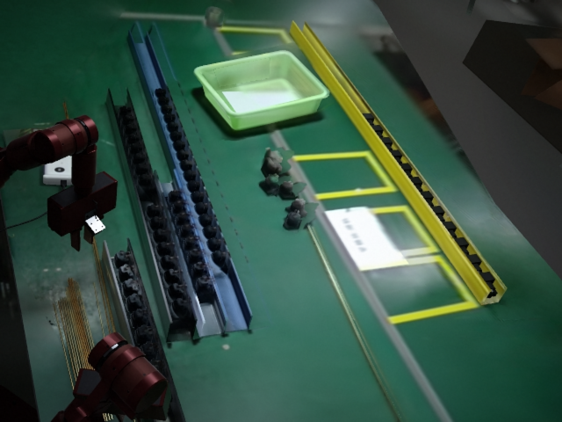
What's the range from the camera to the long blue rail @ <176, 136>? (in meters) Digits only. 1.95
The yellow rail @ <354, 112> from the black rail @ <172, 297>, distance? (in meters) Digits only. 1.03
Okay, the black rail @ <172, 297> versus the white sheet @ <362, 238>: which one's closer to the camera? black rail
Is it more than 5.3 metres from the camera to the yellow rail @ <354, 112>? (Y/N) N
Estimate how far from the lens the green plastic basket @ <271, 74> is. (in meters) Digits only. 2.38
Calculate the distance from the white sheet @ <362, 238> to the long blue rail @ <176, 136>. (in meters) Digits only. 0.58
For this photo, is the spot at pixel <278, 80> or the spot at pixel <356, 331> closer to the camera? spot at pixel <356, 331>
